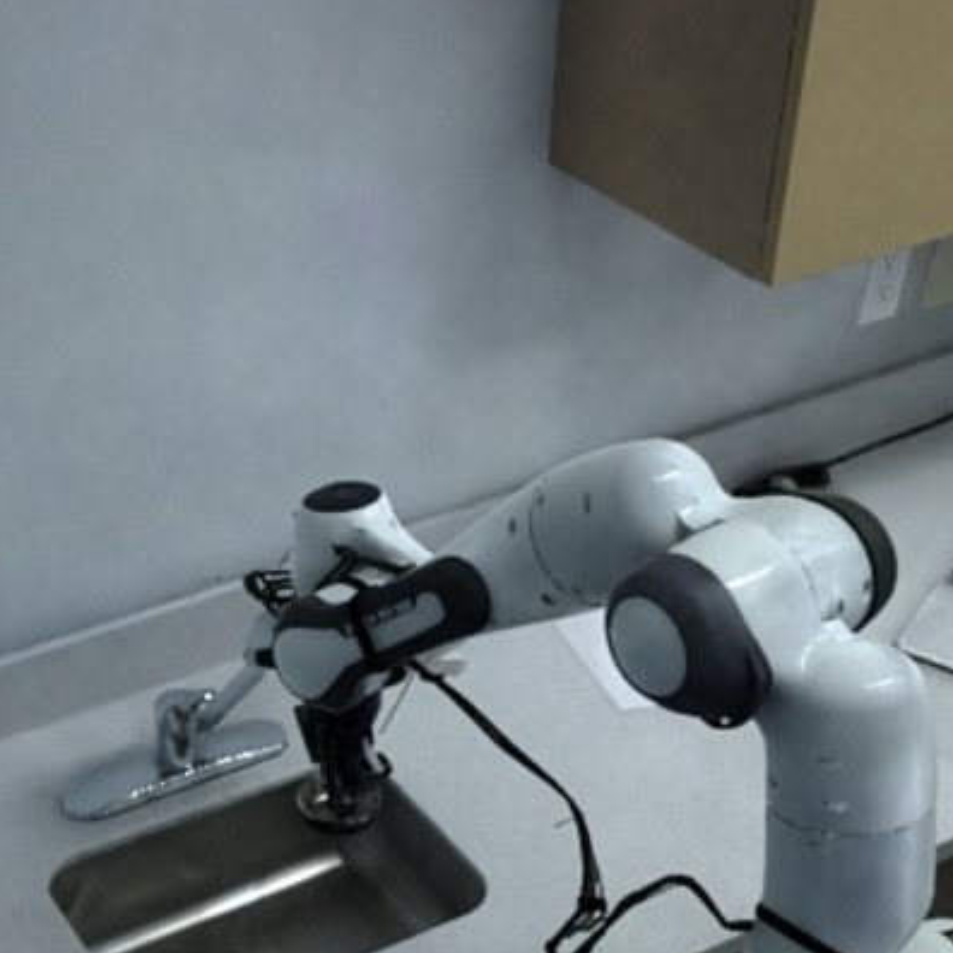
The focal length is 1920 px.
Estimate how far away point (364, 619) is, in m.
1.490
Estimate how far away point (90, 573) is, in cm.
200.9
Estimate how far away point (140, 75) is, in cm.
172.9
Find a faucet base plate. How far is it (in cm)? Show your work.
Location: (121, 792)
Edge pixels: (63, 807), (283, 727)
Size in the image = sqrt((283 - 63)^2 + (807 - 727)^2) = 234 px
True size ≈ 25.6 cm
Depth = focal length * true size / size in the image = 1920 * 25.6 / 234 = 210.1 cm
